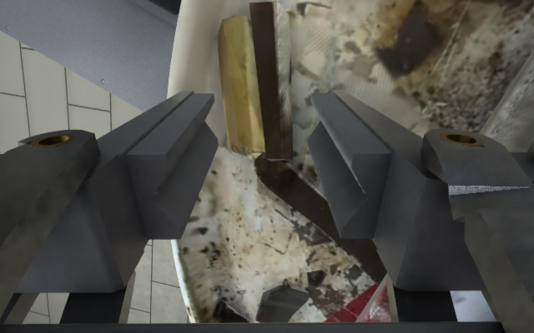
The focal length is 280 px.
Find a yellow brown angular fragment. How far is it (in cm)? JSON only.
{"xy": [261, 86], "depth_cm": 11.3}
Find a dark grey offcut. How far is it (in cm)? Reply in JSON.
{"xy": [275, 311], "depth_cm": 15.8}
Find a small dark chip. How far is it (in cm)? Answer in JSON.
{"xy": [319, 276], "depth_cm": 15.1}
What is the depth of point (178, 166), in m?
0.073
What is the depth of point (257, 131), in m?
0.122
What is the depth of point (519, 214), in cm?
2.6
